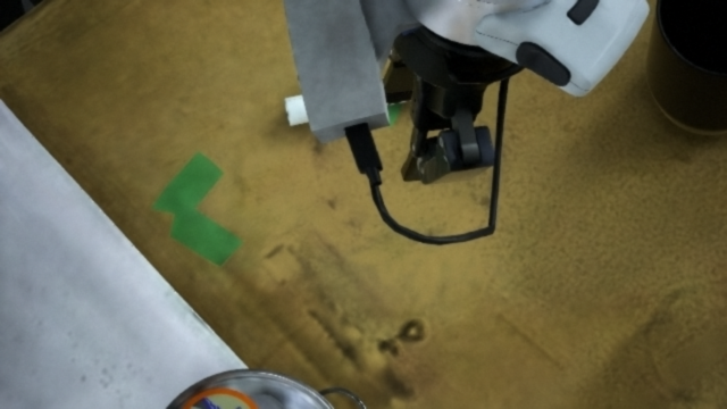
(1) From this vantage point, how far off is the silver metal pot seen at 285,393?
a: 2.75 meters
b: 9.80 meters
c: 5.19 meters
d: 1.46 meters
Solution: d
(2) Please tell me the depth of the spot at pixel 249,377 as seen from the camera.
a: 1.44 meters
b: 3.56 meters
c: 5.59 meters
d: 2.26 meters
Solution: a
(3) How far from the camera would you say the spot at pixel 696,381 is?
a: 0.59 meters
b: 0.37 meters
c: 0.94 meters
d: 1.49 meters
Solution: d
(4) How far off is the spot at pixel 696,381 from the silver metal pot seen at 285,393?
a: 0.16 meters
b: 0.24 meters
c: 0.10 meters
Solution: b
